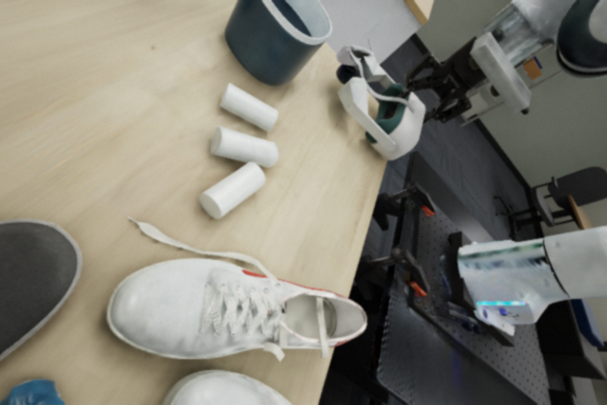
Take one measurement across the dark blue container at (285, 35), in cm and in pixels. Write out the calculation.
Actual size ≈ 15.1 cm
Edges: (226, 43), (323, 43)
Size in the image = 323 - 226 = 97 px
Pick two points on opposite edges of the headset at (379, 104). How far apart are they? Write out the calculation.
Actual size ≈ 23.2 cm
Edges: (337, 53), (414, 145)
Size in the image = √((414 - 337)² + (145 - 53)²) = 120 px
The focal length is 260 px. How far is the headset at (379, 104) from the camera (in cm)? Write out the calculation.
Depth = focal length × actual size / size in the image = 260 × 23.2 / 120 = 50.3 cm
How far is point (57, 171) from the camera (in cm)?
23.1
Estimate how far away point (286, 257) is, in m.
0.340
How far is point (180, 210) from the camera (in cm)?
28.1
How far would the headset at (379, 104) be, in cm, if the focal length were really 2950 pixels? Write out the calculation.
Depth = focal length × actual size / size in the image = 2950 × 23.2 / 120 = 570.3 cm
